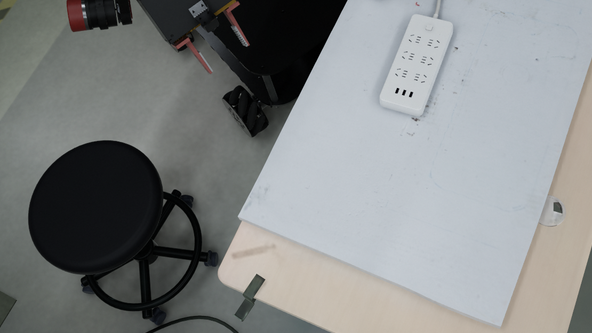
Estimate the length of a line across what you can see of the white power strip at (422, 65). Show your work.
Actual size ≈ 8.9 cm
Edges: (395, 55), (438, 71)
Size in the image = √((438 - 395)² + (71 - 55)²) = 46 px
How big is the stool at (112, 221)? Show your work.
Actual size ≈ 47.7 cm
Edges: (49, 166), (185, 286)
Size in the image = √((185 - 49)² + (286 - 166)²) = 181 px
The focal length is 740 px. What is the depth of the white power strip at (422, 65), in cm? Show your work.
Depth = focal length · actual size / size in the image = 740 · 8.9 / 46 = 143.2 cm
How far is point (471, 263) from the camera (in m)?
1.285
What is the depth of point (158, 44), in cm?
245.7
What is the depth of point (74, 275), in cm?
210.4
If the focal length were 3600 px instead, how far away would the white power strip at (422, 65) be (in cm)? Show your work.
Depth = focal length · actual size / size in the image = 3600 · 8.9 / 46 = 696.5 cm
